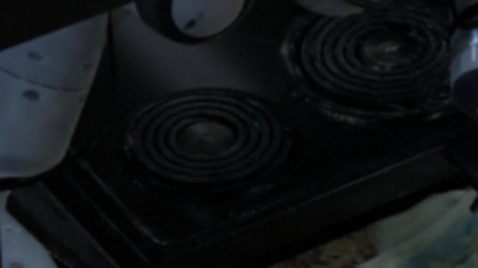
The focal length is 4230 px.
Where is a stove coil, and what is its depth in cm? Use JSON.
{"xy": [214, 145], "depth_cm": 427.8}
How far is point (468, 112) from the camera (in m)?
3.90
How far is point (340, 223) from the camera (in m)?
4.26
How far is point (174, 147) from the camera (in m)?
4.27
